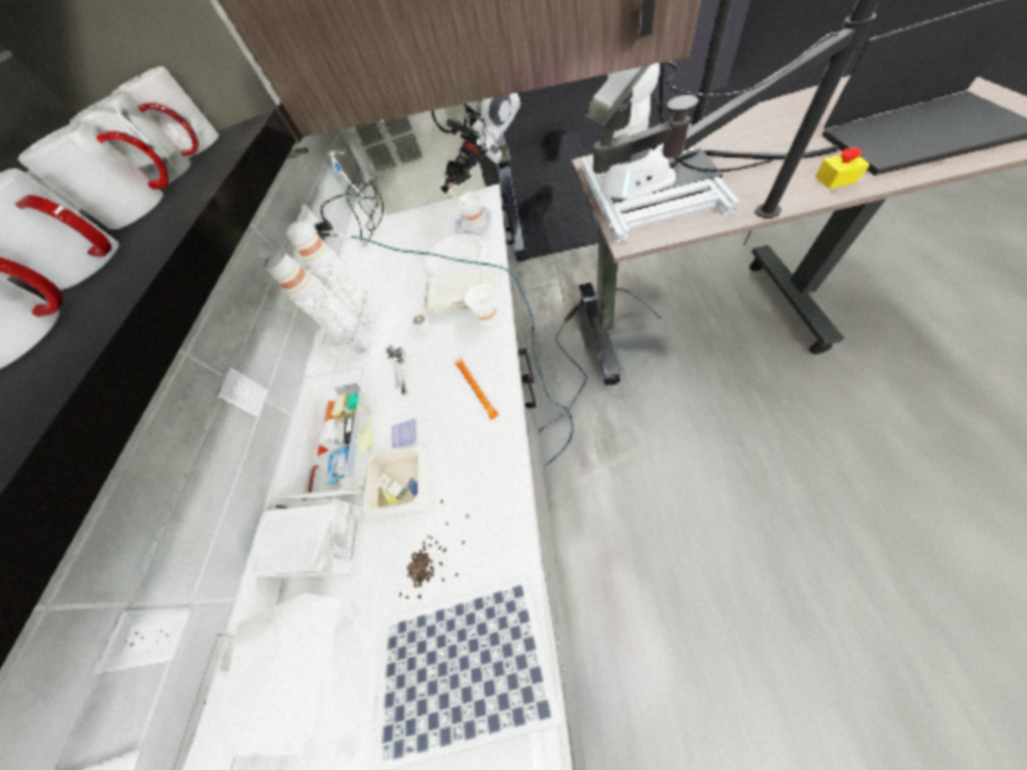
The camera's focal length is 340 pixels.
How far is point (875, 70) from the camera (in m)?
0.947
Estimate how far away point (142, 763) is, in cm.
52.2
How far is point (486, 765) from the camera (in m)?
0.552
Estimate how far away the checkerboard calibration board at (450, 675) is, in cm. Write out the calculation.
Physical size ≈ 30.5 cm
Edges: (378, 695), (544, 650)
Size in the image = √((544 - 378)² + (695 - 650)²) = 172 px
Distance from the camera = focal length × physical size / size in the image = 340 × 30.5 / 172 = 60.3 cm
